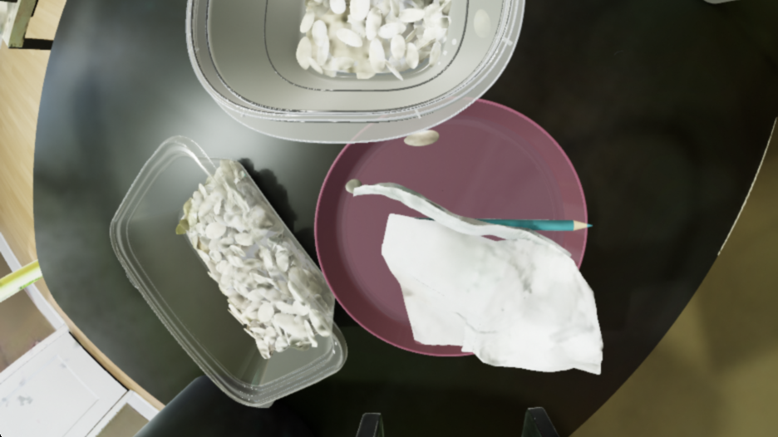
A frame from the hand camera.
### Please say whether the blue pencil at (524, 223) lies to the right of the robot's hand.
yes

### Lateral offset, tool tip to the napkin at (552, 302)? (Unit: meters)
0.072 meters to the right

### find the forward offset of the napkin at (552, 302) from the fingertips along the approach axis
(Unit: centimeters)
8.6 centimeters

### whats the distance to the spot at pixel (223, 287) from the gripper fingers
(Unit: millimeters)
212 millimeters

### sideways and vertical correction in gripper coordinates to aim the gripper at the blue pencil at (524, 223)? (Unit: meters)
0.053 meters to the right and 0.072 meters up

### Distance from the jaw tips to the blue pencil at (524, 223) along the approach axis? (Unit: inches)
3.9 inches

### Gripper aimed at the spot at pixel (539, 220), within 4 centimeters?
no

